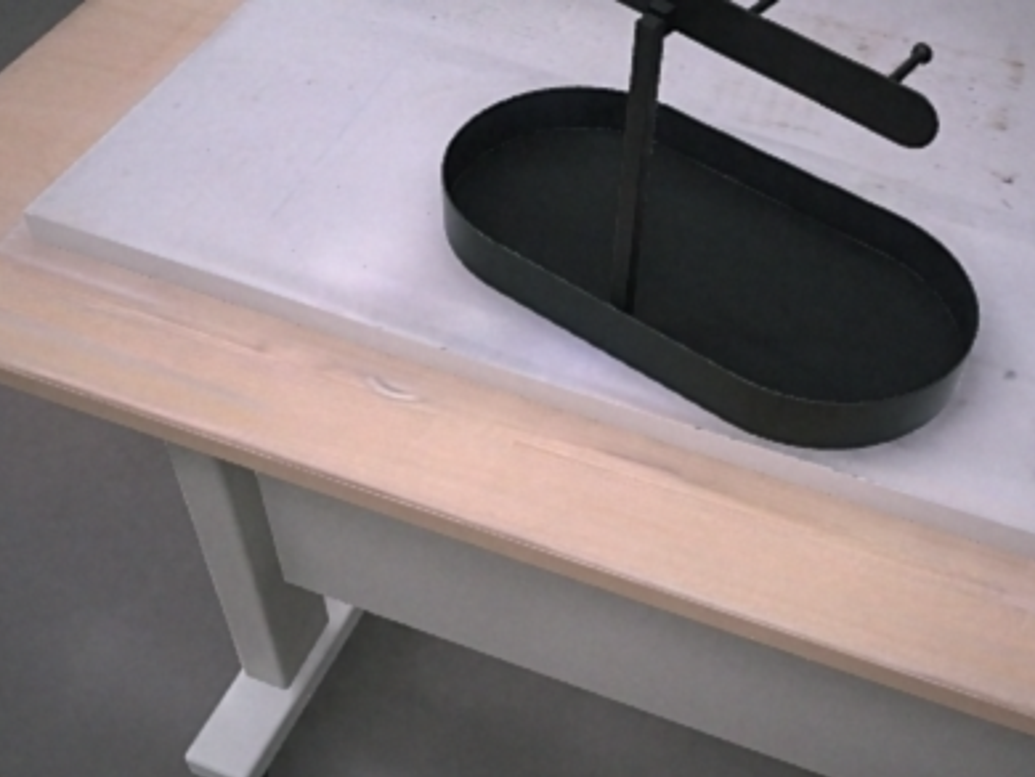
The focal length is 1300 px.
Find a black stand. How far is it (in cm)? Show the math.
Position in the image: (712, 282)
Opposite edges: (459, 129), (968, 277)
Size in pixels = √((968 - 459)² + (277 - 129)²) = 530 px
True size ≈ 28.5 cm
Depth = focal length × true size / size in pixels = 1300 × 28.5 / 530 = 69.9 cm
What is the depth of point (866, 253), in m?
0.695
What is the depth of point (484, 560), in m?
0.912
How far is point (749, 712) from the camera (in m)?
0.928
